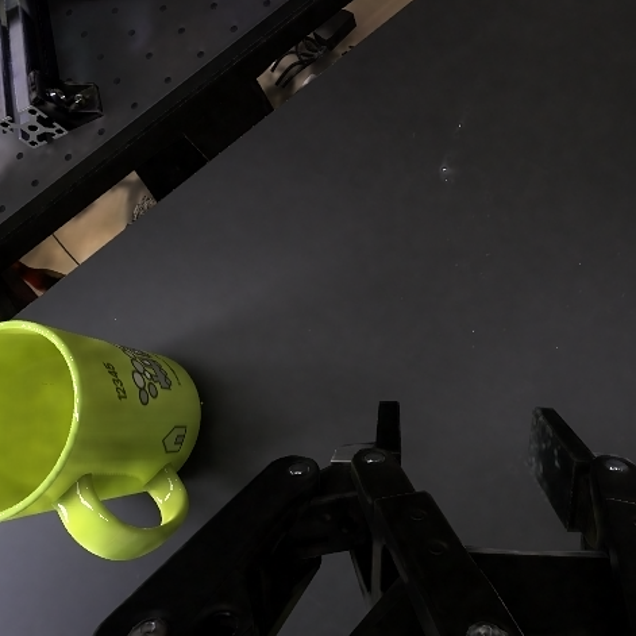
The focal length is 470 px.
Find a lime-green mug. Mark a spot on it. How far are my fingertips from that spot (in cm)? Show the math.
Where the fingertips would meet: pixel (462, 428), depth ~ 16.5 cm
Lime-green mug: pixel (70, 442), depth ~ 18.9 cm
Ahead = object depth - fingertip depth = 18.9 - 16.5 = 2.4 cm
Right of the fingertips ~ -15.5 cm
Down from the fingertips ~ 1.2 cm
Distance = sqrt(ahead**2 + right**2 + down**2) = sqrt(2.4**2 + (-15.5)**2 + 1.2**2) = 15.7 cm
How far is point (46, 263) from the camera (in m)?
1.293
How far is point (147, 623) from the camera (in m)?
0.067
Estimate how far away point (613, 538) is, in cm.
8.4
